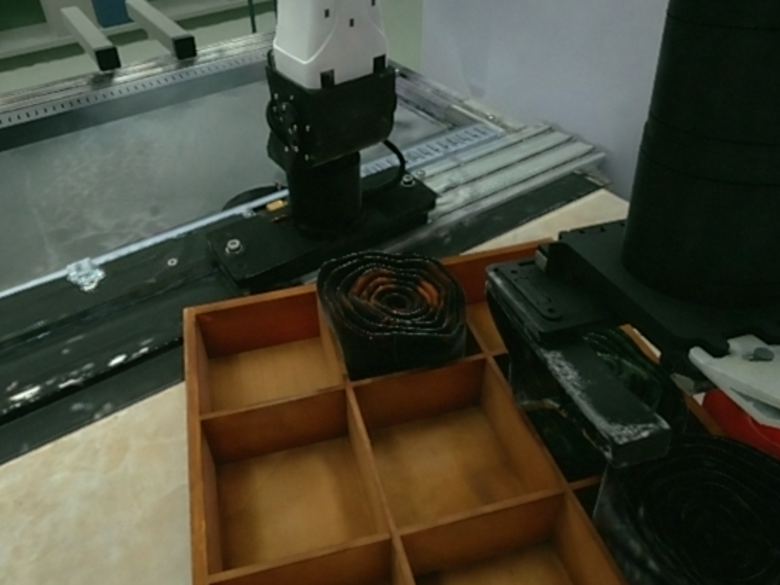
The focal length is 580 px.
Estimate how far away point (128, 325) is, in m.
0.443
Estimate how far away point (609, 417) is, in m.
0.191
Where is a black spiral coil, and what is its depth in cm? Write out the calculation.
Position in the image: (423, 326)
Edge pixels: (329, 323), (463, 294)
Span in the image = √((463 - 329)² + (323 - 294)²) = 137 px
Physical span ≈ 8.4 cm
Depth = focal length · physical span / span in the image = 580 · 8.4 / 137 = 35.6 cm
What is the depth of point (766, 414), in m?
0.162
